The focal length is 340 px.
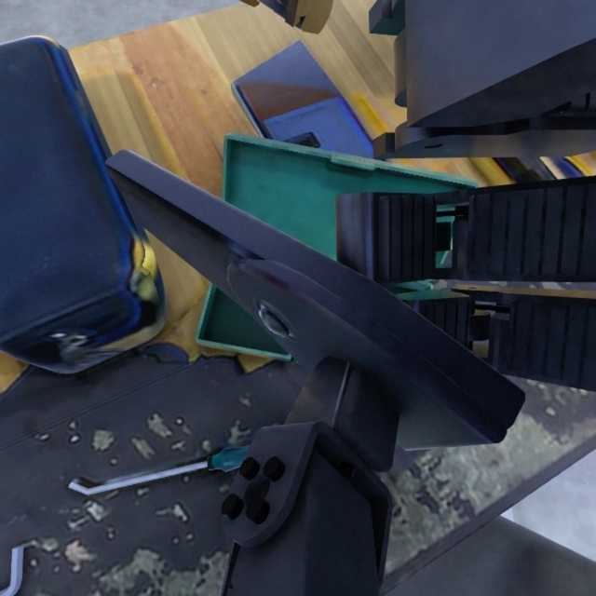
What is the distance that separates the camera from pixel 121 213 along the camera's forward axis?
0.619 ft

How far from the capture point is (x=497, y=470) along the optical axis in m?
0.211

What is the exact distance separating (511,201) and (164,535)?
0.227 metres

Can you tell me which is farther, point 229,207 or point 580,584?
point 580,584

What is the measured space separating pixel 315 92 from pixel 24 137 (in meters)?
0.205

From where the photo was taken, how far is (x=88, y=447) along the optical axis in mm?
199

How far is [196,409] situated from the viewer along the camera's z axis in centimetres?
20.9

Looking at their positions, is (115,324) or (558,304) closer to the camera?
(558,304)

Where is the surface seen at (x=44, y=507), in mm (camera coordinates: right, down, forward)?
(-141, 117, 188)

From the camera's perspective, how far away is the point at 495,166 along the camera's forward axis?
0.863 feet

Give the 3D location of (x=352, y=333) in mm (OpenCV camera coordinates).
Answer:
(11, 8, 71)

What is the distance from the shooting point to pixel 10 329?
0.167 metres

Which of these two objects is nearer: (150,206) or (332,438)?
(332,438)

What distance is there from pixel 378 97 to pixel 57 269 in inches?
11.06

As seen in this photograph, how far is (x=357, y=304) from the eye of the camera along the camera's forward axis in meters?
0.073

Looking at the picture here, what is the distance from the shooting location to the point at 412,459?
20.9cm

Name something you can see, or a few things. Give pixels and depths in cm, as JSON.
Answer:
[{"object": "black snap pouch", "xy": [345, 307], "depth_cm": 7.2}, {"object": "green handled pick", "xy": [225, 456], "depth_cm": 19.1}]

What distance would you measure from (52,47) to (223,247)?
0.793 ft
